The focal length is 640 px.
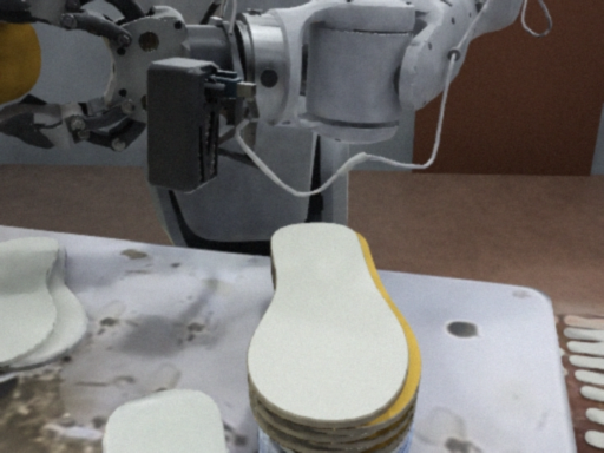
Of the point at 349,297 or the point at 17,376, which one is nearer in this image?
the point at 349,297

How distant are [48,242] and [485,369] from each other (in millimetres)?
345

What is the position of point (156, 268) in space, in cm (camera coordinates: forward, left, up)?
(48.9, 11.1, -3.2)

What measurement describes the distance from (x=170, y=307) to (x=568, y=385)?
1.468 m

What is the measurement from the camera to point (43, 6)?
38.5cm

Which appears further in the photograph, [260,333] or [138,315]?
[138,315]

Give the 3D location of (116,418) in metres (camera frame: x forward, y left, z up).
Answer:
(0.299, 0.087, -0.090)

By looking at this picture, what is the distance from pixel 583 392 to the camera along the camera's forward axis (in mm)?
1600

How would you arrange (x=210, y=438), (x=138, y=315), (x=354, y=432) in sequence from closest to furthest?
1. (x=354, y=432)
2. (x=210, y=438)
3. (x=138, y=315)

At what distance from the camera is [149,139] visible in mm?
341

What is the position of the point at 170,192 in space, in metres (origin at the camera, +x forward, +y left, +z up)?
(0.767, 0.158, 0.040)

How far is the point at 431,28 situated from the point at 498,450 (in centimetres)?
30.4

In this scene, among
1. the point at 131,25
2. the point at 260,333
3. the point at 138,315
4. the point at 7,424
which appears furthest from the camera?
the point at 138,315

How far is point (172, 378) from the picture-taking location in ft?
1.201

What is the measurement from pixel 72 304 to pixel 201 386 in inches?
5.01

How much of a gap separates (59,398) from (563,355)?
166.2 centimetres

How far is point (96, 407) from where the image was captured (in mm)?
344

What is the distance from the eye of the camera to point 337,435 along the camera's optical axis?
0.851ft

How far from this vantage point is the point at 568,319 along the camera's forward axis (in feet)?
6.332

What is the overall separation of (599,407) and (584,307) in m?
0.503

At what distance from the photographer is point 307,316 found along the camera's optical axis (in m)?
0.323

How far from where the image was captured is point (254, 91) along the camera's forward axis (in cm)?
33.8

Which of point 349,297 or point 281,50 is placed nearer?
point 349,297
